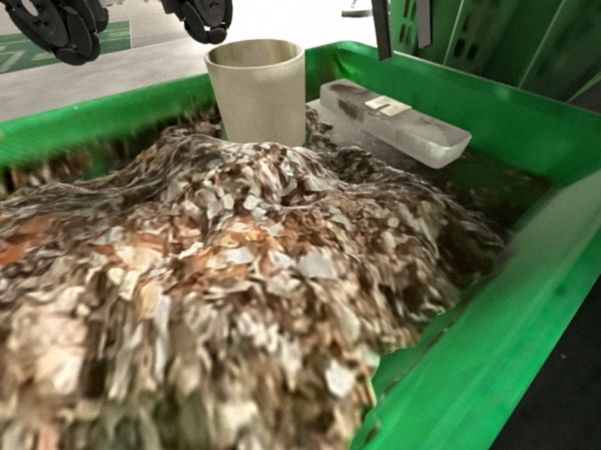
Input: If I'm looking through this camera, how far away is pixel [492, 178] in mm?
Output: 232 mm
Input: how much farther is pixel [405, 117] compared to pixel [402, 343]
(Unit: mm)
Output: 155 mm
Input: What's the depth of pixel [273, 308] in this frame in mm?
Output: 98 mm
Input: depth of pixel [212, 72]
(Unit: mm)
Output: 199 mm
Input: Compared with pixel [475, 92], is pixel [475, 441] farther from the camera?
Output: nope
